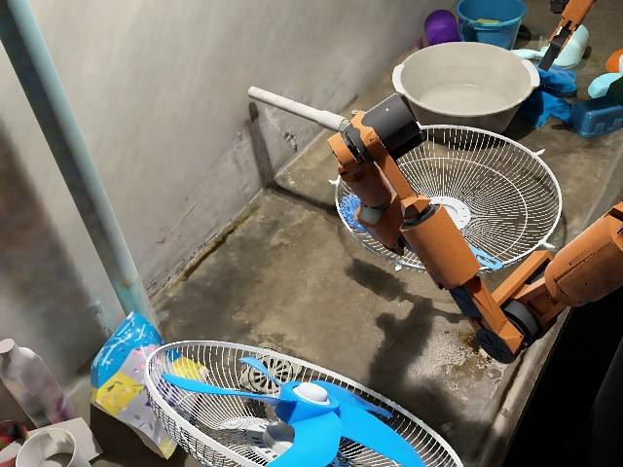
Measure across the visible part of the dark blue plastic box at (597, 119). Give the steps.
Actual size ~ 8.3 cm
Opposite edges: (592, 99), (601, 135)
Size in pixels = sqrt((601 - 592)**2 + (135 - 99)**2) = 37 px
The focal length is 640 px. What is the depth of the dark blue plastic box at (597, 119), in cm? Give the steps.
Depth = focal length * actual size / size in pixels = 640 * 8.3 / 37 = 143.6 cm
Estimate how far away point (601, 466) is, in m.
1.340
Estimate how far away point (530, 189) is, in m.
1.327
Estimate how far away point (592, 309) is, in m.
2.233
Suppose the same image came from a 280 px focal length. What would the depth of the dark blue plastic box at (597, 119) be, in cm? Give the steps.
Depth = focal length * actual size / size in pixels = 280 * 8.3 / 37 = 62.8 cm
